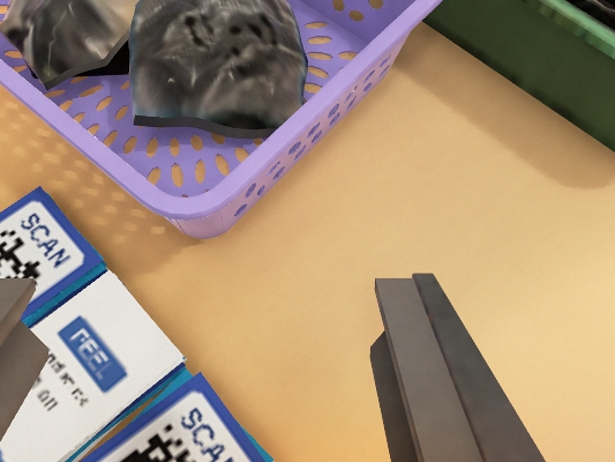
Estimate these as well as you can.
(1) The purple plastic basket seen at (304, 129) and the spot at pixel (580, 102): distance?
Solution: 15.2 cm.
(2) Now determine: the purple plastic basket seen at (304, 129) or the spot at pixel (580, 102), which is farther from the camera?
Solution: The spot at pixel (580, 102).
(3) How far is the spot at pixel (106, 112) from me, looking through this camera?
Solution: 31.3 cm.
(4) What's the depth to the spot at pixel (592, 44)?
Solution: 26.4 cm.
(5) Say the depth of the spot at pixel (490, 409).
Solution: 8.7 cm.
